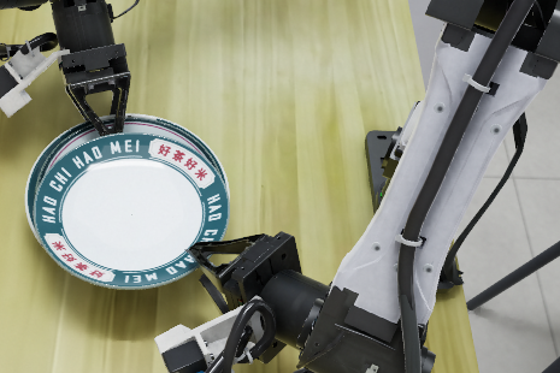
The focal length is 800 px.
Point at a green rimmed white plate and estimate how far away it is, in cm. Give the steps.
Pixel: (148, 213)
Edge pixels: (33, 211), (230, 211)
Size in pixels = 230 - 33 = 197 px
Actual size ≈ 18.8 cm
Distance from the camera = focal length · actual size / size in pixels = 800 · 18.8 / 197 = 76.3 cm
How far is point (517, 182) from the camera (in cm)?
181.8
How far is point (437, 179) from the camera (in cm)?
45.2
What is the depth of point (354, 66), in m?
0.97
